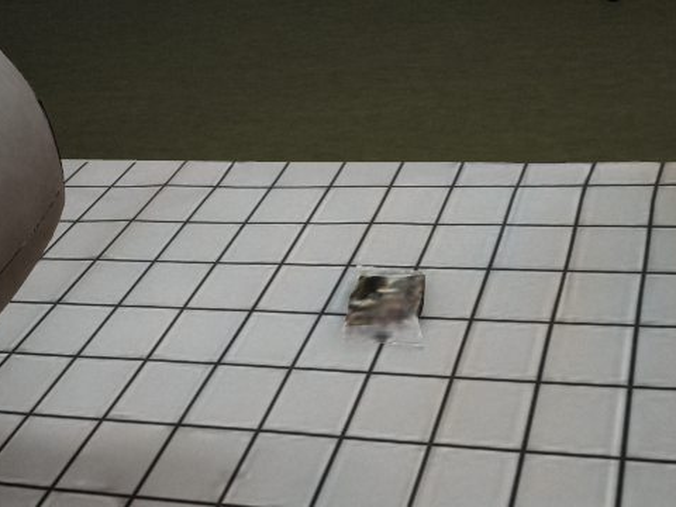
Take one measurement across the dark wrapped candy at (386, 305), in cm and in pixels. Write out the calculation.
True span ≈ 3.8 cm
Endpoints: (347, 304), (423, 306)
Span in pixels = √((423 − 347)² + (306 − 304)²) = 76 px
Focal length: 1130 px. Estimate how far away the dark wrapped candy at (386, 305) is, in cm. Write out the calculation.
Depth = focal length × true span / span in pixels = 1130 × 3.8 / 76 = 56.5 cm
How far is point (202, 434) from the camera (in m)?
0.492
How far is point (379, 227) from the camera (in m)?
0.641
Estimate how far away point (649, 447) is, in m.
0.442
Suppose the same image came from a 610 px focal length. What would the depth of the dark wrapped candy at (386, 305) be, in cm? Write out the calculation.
Depth = focal length × true span / span in pixels = 610 × 3.8 / 76 = 30.5 cm
